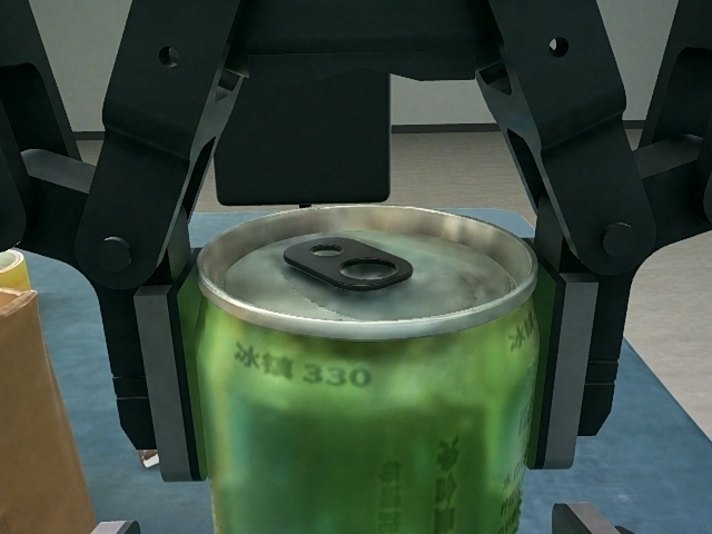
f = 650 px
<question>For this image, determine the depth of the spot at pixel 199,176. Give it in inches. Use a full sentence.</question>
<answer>Measured from the camera, the spot at pixel 199,176 is 4.4in away.</answer>
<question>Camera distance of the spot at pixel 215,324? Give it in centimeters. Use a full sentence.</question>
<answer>In camera coordinates, the spot at pixel 215,324 has a depth of 9.6cm.</answer>
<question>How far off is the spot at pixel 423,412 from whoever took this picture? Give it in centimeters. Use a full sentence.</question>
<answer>The estimated depth of the spot at pixel 423,412 from the camera is 8.6cm.</answer>
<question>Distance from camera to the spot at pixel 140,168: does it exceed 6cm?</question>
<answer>yes</answer>
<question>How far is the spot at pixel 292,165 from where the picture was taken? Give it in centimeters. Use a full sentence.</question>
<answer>Along the camera's viewing axis, the spot at pixel 292,165 is 157.9cm out.</answer>
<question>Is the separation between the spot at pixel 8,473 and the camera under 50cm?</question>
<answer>yes</answer>
